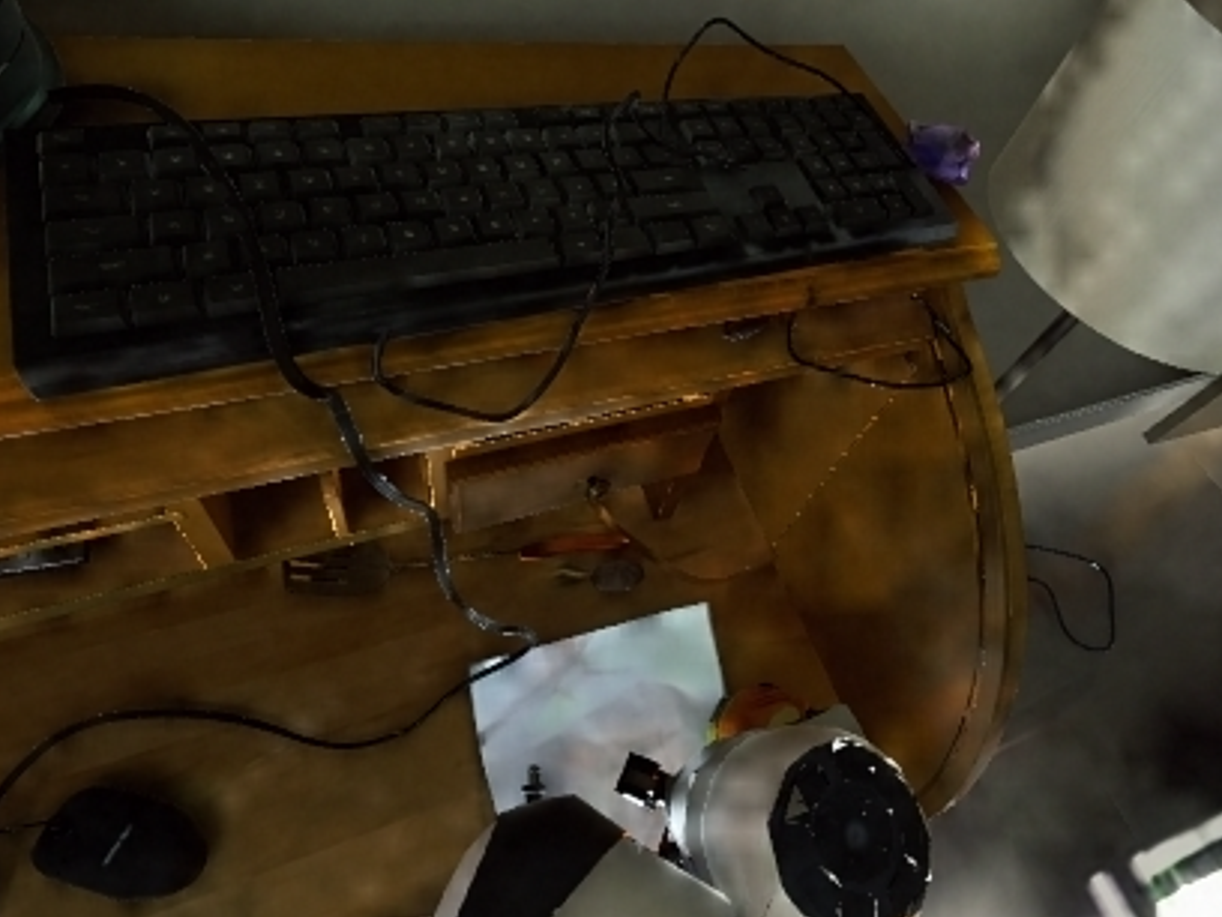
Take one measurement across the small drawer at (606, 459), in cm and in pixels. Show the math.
Physical size ≈ 20.7 cm
Opposite edges: (446, 498), (715, 434)
Size in pixels = sqrt((715 - 446)^2 + (498 - 434)^2) = 277 px
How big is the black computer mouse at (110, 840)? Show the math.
Physical size ≈ 10.9 cm
Opposite edges: (48, 820), (203, 871)
Size in pixels = sqrt((203 - 48)^2 + (871 - 820)^2) = 163 px
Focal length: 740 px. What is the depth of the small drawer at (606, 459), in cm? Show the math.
Distance = focal length * physical size / size in pixels = 740 * 20.7 / 277 = 55.3 cm
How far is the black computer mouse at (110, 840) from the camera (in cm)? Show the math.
Distance = focal length * physical size / size in pixels = 740 * 10.9 / 163 = 49.5 cm
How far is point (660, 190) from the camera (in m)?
0.393
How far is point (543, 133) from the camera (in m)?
0.394
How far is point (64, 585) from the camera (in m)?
0.472
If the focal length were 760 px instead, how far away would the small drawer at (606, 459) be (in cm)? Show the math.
Distance = focal length * physical size / size in pixels = 760 * 20.7 / 277 = 56.8 cm
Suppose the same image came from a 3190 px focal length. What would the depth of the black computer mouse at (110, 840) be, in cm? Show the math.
Distance = focal length * physical size / size in pixels = 3190 * 10.9 / 163 = 213.3 cm
